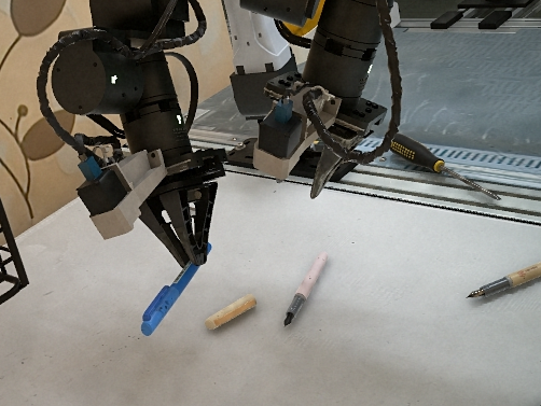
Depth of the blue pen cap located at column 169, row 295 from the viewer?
0.677 metres
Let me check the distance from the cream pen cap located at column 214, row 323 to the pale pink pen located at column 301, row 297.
0.089 metres
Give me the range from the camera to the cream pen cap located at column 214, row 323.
0.761 metres
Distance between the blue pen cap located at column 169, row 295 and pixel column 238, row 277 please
0.174 metres
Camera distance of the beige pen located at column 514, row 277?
0.729 metres
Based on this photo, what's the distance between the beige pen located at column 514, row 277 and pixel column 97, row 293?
0.445 metres
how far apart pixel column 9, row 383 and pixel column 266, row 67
0.474 metres
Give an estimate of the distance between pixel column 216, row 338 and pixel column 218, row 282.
0.098 metres
